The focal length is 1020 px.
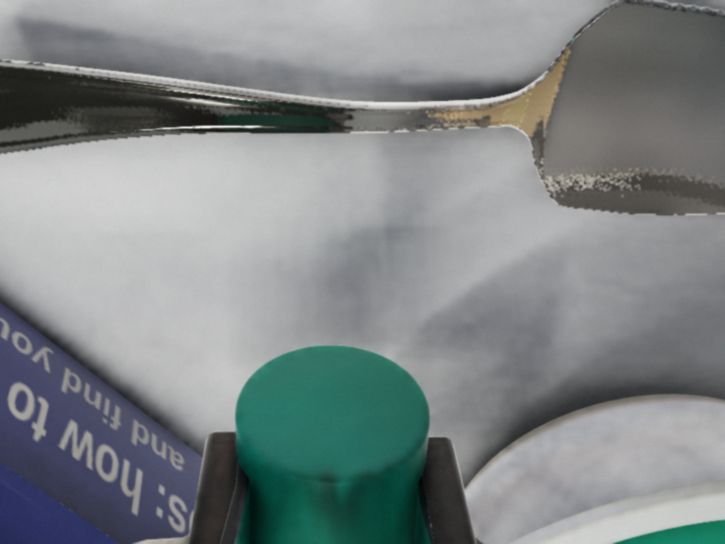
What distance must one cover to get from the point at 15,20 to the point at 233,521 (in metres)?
0.103

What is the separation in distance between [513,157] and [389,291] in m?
0.042

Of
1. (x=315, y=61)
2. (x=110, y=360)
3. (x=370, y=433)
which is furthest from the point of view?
(x=110, y=360)

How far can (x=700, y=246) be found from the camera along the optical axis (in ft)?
0.753

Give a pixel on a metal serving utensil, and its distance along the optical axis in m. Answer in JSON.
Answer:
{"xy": [628, 149], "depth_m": 0.211}

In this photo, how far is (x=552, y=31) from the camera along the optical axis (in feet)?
0.647

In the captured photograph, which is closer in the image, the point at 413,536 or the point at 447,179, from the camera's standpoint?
the point at 413,536

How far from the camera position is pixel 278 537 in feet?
0.527

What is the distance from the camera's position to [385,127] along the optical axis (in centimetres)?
18.8

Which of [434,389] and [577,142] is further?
[434,389]

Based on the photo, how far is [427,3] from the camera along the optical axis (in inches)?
7.55

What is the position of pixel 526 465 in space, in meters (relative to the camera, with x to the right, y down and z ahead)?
(0.037, 0.044, 0.234)

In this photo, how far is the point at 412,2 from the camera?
0.191 m

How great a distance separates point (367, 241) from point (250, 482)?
0.253ft

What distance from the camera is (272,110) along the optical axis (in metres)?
0.182

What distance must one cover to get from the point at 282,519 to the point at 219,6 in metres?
0.095

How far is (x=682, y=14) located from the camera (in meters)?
0.195

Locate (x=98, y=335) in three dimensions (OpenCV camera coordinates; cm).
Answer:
(-6.1, 1.5, 23.2)
